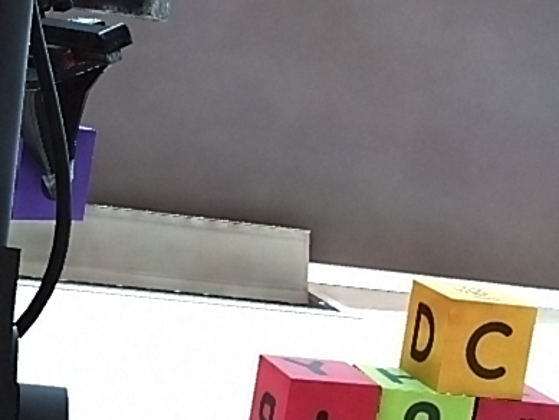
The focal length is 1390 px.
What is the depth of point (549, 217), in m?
1.38
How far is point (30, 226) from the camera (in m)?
1.18
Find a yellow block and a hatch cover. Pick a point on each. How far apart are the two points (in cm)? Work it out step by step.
Yellow block: pixel (457, 360), depth ≈ 71.1 cm
Hatch cover: pixel (265, 262), depth ≈ 124.7 cm
Offset across the image ≈ 9.5 cm
Depth offset = 124.7 - 71.1 = 53.6 cm
Distance = √(offset across the image² + depth offset²) = √(9.5² + 53.6²) = 54.4 cm
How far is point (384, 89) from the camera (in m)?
1.31
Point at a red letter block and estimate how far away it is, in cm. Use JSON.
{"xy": [326, 399], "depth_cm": 69.1}
